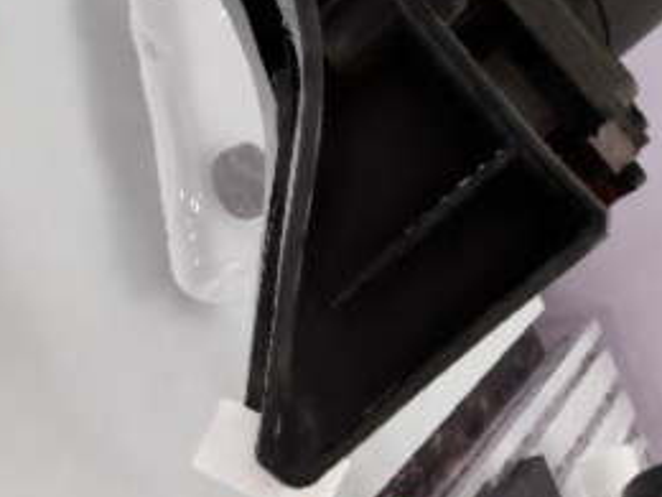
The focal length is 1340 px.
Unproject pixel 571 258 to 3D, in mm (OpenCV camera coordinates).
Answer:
(46, 2, 256)

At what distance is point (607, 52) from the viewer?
0.265 metres

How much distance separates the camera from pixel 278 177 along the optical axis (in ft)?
1.001

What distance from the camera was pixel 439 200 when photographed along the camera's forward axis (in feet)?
0.887

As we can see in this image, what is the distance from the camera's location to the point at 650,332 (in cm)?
82.5

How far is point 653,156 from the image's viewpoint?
0.791 m

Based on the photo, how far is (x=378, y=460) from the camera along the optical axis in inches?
22.76

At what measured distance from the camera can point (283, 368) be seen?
0.261 metres

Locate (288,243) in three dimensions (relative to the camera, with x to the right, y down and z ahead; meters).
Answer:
(-0.008, -0.001, 0.262)

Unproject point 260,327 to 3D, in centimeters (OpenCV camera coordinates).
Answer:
(-1.6, 1.8, 29.9)

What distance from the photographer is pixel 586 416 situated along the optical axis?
0.781 metres

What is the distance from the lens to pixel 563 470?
75.2 cm
